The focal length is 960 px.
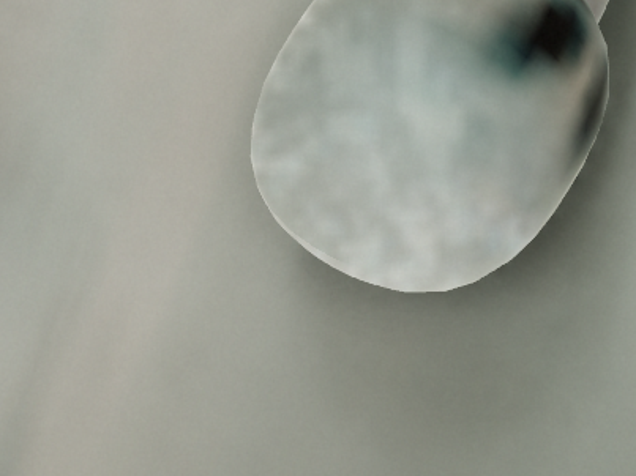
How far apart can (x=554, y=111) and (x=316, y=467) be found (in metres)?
0.082

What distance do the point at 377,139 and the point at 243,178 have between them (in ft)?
0.195

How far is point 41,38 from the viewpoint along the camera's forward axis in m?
0.204

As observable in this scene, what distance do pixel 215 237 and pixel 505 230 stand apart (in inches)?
2.58

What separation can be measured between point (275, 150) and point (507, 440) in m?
0.076

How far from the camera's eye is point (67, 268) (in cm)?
19.3

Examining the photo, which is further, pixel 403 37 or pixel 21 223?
pixel 21 223

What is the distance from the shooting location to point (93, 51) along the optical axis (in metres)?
0.203

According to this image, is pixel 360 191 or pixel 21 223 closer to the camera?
pixel 360 191

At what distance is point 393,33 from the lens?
0.145 meters

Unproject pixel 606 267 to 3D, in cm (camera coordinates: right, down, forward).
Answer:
(5.8, 0.6, 19.4)

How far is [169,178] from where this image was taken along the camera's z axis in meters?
0.197

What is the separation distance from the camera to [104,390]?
0.188 meters

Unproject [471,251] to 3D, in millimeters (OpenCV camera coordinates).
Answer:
(24, 2, 153)

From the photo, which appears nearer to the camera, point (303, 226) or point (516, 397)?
point (303, 226)

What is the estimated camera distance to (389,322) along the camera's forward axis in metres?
0.191

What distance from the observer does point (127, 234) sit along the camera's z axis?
195mm

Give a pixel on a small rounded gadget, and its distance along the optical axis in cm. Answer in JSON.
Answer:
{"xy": [467, 144], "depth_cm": 14.4}
